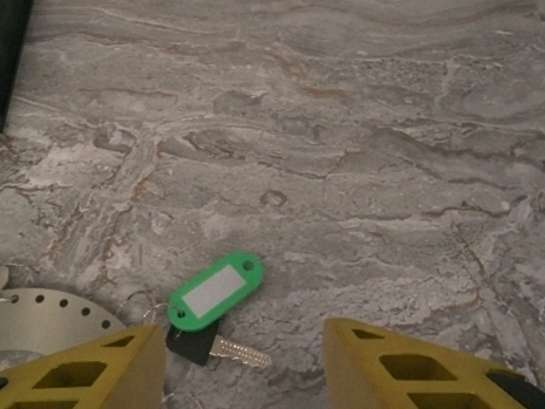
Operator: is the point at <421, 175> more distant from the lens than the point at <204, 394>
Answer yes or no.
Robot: Yes
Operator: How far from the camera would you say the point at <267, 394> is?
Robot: That's 16.2 cm.
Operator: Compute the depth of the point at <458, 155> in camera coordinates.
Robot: 24.0 cm from the camera.
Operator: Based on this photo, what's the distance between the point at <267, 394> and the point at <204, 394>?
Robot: I'd say 2.7 cm.
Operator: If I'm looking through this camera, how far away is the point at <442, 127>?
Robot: Estimated at 25.1 cm.
